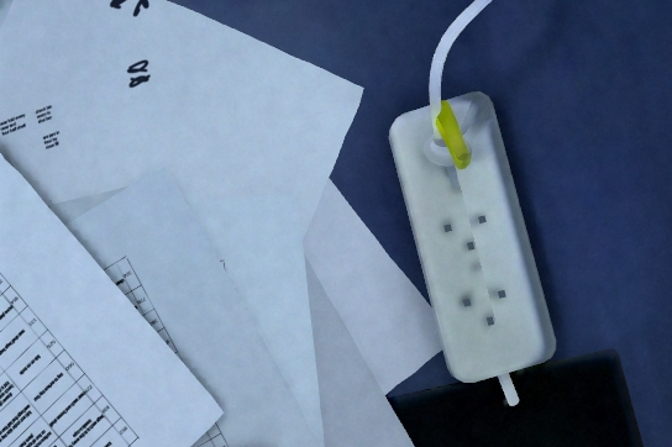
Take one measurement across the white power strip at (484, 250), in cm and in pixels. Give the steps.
True size ≈ 5.9 cm
Endpoints: (421, 267), (528, 239)
Apparent size = √((528 - 421)² + (267 - 239)²) = 111 px
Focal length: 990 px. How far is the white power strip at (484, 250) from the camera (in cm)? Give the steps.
Depth = focal length × true size / apparent size = 990 × 5.9 / 111 = 52.6 cm
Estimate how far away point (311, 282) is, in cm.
55.1
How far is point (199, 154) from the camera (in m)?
0.56
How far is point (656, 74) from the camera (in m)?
0.54
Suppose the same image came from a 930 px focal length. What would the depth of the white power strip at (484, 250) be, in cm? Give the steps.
Depth = focal length × true size / apparent size = 930 × 5.9 / 111 = 49.4 cm
